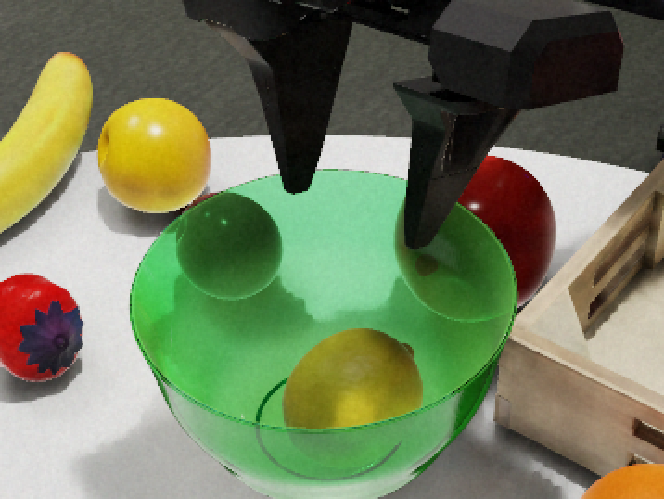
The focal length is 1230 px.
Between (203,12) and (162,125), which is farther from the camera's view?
(162,125)

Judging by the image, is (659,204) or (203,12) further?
(659,204)

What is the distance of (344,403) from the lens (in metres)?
0.490

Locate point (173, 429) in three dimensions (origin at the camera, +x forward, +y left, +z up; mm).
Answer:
(546, 69, -78)

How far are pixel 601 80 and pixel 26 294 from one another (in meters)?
0.274

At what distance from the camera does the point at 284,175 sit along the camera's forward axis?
50.3cm

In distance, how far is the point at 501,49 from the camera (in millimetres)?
380

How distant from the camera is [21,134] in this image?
0.655 meters

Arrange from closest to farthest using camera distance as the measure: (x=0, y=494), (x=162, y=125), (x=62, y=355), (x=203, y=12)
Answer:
(x=203, y=12)
(x=0, y=494)
(x=62, y=355)
(x=162, y=125)

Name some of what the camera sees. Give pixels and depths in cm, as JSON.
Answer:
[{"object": "yellow fruit", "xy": [160, 145], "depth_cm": 62.8}, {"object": "small red fruit", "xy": [32, 332], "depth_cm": 54.7}]

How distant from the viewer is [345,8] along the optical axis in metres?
0.443

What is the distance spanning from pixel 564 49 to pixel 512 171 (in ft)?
0.598

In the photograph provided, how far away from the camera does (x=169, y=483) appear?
0.524 meters

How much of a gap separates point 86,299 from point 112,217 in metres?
0.063

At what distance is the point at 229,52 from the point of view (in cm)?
220.3

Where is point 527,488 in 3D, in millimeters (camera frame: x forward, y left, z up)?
(516, -82, -100)

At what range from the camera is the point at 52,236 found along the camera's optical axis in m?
0.649
